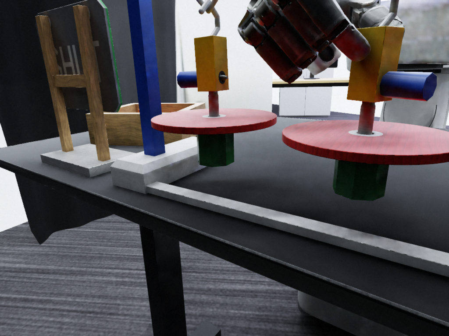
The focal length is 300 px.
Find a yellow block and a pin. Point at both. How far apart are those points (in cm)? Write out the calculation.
Yellow block: at (214, 56), depth ≈ 26.9 cm
Pin: at (404, 87), depth ≈ 19.0 cm
Offset in the image plane ≈ 13.2 cm
Depth offset = 26.9 - 19.0 = 7.9 cm
Total distance = sqrt(offset in the image plane^2 + depth offset^2) = sqrt(13.2^2 + 7.9^2) = 15.4 cm
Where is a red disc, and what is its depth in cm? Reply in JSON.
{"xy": [341, 136], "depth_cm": 21.8}
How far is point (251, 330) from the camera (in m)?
1.052
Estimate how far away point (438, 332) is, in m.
0.165
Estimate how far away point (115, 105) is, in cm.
38.2
